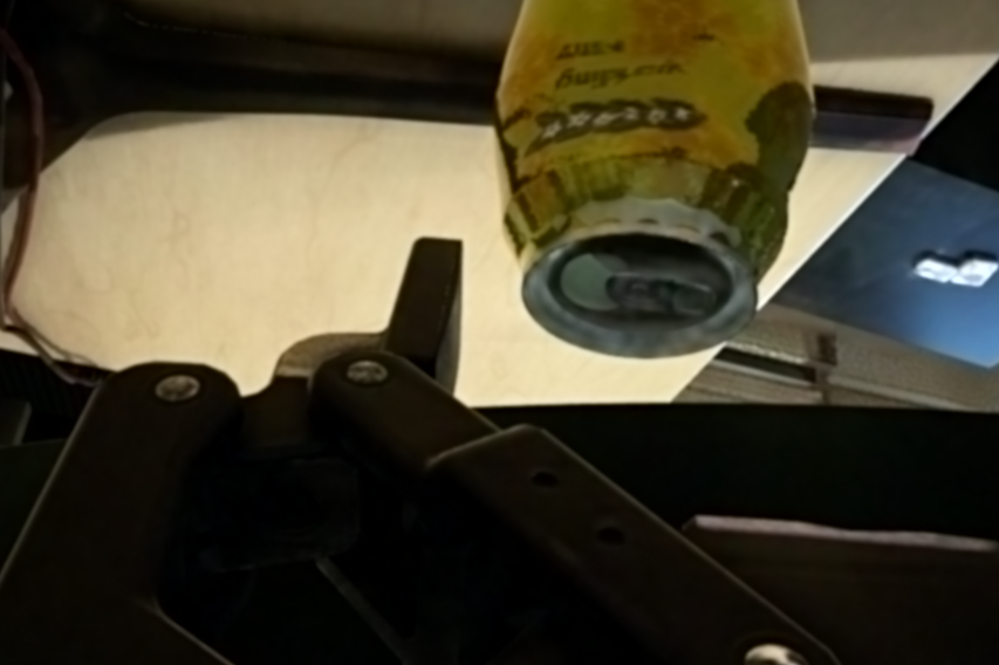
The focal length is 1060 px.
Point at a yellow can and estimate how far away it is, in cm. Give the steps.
Location: (631, 238)
Opposite edges: (494, 159), (805, 159)
Size in the image = 805 − 494 = 311 px
Physical size ≈ 7.2 cm
Distance from the camera = focal length × physical size / size in the image = 1060 × 7.2 / 311 = 24.5 cm
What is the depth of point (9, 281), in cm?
47.5
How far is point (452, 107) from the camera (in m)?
0.350
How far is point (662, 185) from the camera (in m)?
0.221
